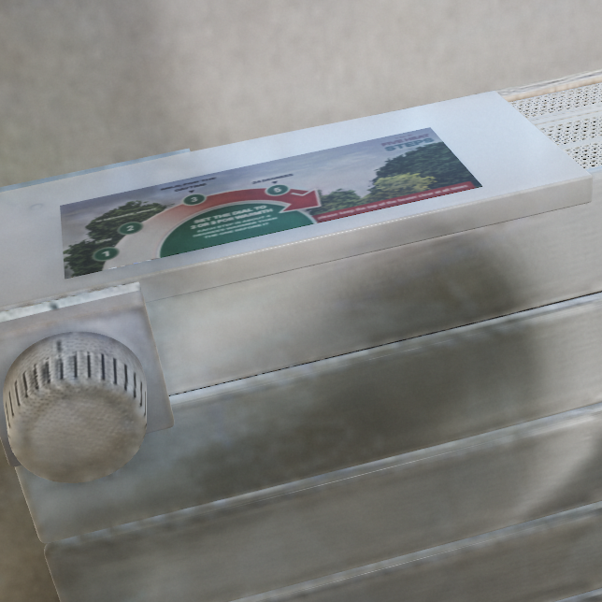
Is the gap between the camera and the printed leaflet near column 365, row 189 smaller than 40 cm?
No.
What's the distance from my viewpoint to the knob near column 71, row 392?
44.2 cm.
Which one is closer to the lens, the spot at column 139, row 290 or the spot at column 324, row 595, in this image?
The spot at column 139, row 290.
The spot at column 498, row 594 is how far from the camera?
64.3 cm.
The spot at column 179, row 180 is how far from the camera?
54.7 cm.
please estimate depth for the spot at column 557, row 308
54.3 cm.
